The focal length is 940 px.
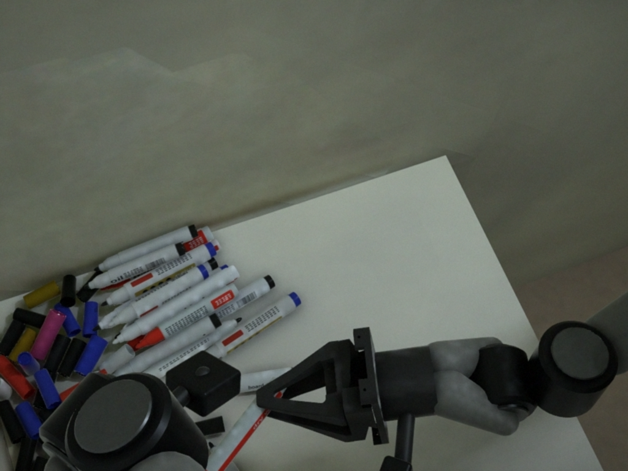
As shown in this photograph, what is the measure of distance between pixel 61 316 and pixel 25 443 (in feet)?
0.424

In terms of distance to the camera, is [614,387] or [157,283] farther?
[614,387]

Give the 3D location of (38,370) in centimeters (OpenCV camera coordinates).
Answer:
(-28.2, 13.8, 95.9)

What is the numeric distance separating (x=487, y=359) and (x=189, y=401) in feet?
0.821

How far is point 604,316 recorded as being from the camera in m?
0.775

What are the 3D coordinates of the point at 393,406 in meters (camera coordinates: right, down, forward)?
(0.063, 0.136, 0.745)

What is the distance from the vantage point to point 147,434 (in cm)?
49.3

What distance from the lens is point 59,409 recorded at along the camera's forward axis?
564 mm

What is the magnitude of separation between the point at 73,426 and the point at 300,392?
0.305 meters

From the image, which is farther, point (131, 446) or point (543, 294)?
point (543, 294)

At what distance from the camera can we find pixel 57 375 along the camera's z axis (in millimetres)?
952

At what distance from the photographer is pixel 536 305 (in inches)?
71.65

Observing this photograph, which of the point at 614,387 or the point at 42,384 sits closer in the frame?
the point at 42,384

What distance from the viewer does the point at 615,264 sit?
1.866 metres

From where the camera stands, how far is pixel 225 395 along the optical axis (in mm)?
693

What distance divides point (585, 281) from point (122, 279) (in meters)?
1.138

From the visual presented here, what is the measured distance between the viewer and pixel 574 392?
0.732 metres

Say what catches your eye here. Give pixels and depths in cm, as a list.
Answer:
- white marker (148, 282): 97.3 cm
- dark yellow cap (33, 301): 97.5 cm
- red striped marker (240, 440): 75.9 cm
